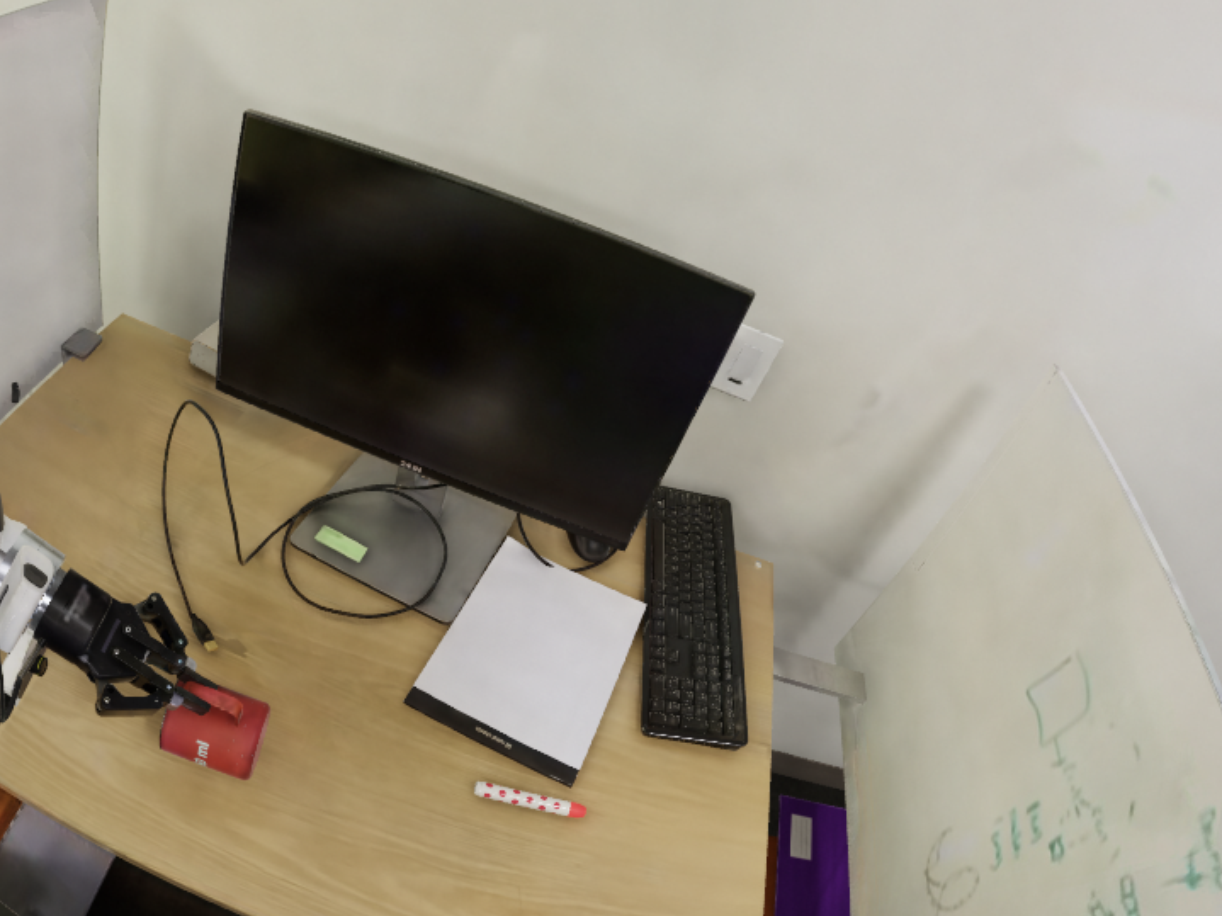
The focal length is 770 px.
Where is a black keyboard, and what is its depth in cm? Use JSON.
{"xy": [682, 610], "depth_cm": 103.7}
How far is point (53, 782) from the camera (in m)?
0.581
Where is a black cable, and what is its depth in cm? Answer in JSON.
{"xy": [201, 629], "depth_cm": 77.2}
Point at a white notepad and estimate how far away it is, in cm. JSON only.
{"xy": [493, 661], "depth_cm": 89.3}
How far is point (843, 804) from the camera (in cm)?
172.4
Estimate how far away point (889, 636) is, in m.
1.087
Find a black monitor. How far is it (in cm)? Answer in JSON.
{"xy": [454, 367], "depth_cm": 78.0}
